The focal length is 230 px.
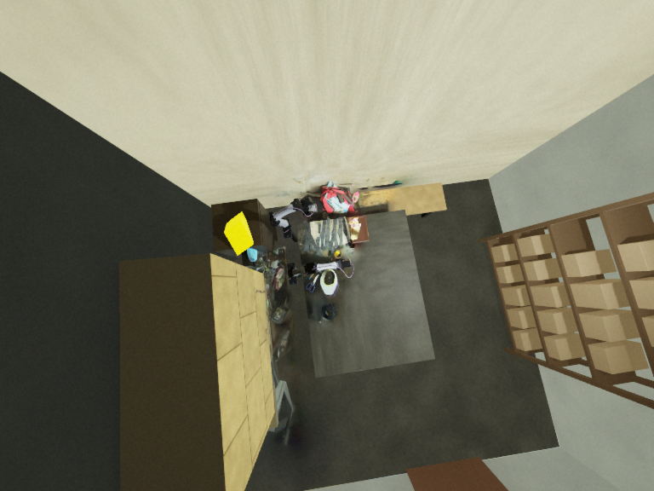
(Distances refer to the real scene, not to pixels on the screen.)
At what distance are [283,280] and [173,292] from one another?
4.855ft

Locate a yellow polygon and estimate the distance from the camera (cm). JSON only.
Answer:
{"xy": [238, 228], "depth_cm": 202.4}

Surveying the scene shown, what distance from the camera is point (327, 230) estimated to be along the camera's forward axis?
2.298 meters

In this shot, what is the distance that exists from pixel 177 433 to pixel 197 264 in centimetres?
89.2

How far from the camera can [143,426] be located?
122.0cm

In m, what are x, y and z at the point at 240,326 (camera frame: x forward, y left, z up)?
(1.660, 0.625, -0.582)

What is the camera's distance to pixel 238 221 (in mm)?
2002

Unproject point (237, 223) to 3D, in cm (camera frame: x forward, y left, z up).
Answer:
(200.3, 78.3, 18.9)

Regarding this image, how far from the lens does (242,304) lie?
5.743ft

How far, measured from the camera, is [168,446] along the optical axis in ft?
3.958

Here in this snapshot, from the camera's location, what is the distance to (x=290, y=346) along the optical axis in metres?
2.638

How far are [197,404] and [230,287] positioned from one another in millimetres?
661

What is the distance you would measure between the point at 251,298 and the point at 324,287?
66.8 cm

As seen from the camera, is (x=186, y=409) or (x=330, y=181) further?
(x=330, y=181)

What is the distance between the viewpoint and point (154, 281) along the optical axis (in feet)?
4.386

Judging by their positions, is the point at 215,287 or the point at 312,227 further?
the point at 312,227

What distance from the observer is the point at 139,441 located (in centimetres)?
120.9
